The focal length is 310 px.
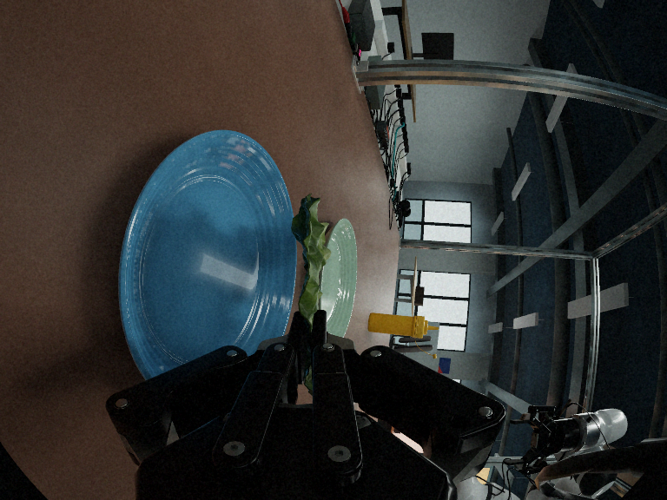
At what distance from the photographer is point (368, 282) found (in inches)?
33.45

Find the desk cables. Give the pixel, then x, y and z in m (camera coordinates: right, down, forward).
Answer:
(399, 101), at (0.267, -0.598, 1.137)

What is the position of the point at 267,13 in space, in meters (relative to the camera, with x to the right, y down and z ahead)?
(-0.066, -0.239, 0.248)

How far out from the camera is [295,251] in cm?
29.9

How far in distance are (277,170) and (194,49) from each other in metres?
0.120

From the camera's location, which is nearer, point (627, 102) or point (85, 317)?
point (85, 317)

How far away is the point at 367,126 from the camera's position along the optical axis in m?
0.728

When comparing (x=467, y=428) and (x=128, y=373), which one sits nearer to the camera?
(x=467, y=428)

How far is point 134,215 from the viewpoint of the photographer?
12.0 centimetres

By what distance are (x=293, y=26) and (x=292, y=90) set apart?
8.6cm

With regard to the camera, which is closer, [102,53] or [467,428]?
[467,428]

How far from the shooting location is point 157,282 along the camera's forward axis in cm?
16.4

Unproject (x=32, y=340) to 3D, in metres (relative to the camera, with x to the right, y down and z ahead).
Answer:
(-0.133, 0.040, 0.088)

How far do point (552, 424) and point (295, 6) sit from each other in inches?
32.55

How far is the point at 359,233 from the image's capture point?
0.694m

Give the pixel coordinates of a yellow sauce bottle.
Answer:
(380,322)

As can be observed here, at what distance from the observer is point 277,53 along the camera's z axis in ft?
0.916

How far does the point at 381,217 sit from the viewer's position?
1007 mm

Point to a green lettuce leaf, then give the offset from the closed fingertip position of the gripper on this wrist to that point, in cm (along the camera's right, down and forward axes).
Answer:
(313,235), offset (0.3, -4.9, -1.3)

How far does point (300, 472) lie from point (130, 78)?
0.194m
